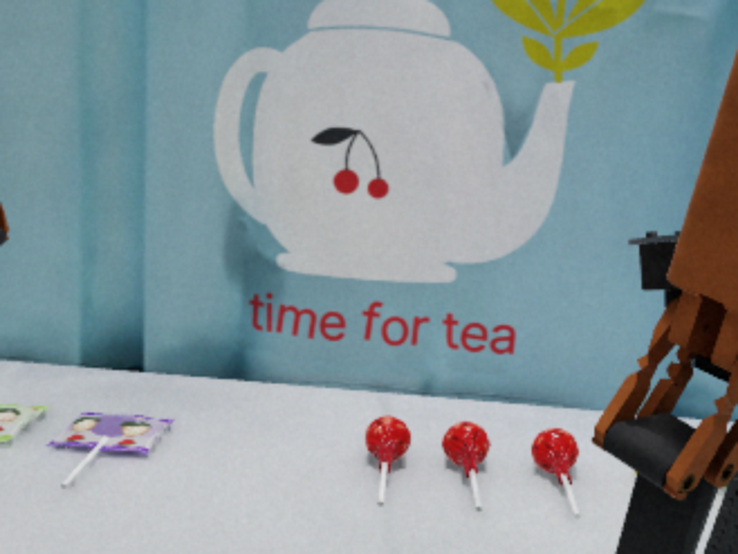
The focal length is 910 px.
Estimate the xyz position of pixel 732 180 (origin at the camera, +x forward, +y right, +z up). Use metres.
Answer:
(0.252, 0.100, 0.026)

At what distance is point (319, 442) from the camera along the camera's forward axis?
0.54 m

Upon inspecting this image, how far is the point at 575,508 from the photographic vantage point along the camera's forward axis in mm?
467

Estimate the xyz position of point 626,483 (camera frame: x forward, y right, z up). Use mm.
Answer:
(519, 146, -117)

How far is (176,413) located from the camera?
1.884 feet

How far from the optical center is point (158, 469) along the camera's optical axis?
0.48 m

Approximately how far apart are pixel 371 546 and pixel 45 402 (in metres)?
0.27

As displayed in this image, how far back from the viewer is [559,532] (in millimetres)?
447

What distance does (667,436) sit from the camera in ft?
0.89

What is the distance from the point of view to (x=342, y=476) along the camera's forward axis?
0.49m

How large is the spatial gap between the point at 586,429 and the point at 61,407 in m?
0.34

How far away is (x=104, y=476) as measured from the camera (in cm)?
46.9
